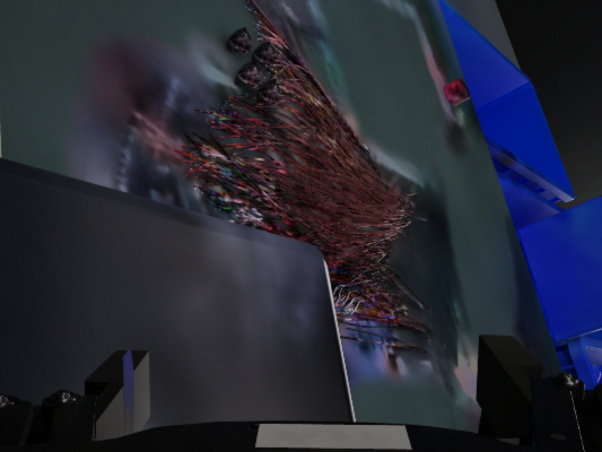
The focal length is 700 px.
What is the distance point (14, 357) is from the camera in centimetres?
17.4

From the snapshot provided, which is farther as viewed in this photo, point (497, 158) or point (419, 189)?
point (497, 158)

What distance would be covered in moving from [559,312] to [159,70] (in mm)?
791

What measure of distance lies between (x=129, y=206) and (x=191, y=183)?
28.8cm

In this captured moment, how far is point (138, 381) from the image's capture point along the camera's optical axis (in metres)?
0.145

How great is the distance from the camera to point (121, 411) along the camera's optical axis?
0.433ft

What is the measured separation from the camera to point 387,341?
0.633 m

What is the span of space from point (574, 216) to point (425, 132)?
34.0 centimetres

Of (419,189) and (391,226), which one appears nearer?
(391,226)

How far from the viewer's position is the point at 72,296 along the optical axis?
0.631 feet

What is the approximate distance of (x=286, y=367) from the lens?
0.796 feet

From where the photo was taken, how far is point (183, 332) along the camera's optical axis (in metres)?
0.216

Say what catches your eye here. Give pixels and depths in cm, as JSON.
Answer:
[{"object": "red cap", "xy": [461, 94], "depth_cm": 102.0}]

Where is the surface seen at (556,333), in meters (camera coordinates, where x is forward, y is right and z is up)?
(1.079, 0.396, -0.167)

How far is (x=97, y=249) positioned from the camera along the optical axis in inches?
8.06

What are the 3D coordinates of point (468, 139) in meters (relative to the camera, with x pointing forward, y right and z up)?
(1.039, 0.249, 0.129)

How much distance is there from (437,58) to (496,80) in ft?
1.964

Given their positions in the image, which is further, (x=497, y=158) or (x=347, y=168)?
(x=497, y=158)
